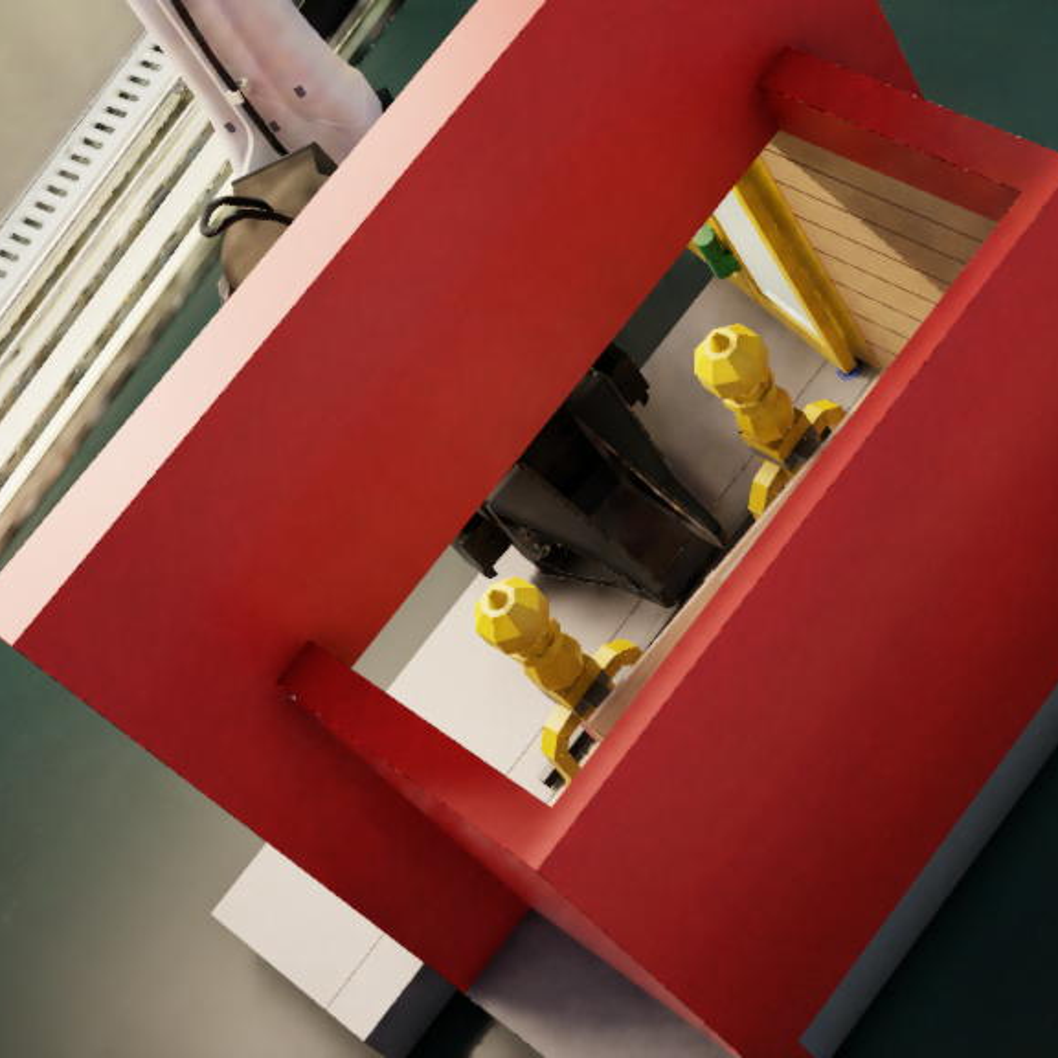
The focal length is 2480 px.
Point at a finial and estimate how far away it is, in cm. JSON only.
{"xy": [728, 351], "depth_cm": 89.8}
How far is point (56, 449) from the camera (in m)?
1.25
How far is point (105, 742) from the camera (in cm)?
112.9
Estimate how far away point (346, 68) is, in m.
1.05
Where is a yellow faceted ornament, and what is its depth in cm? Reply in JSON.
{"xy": [564, 665], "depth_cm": 91.0}
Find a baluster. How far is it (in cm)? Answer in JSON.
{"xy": [787, 423], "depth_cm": 93.3}
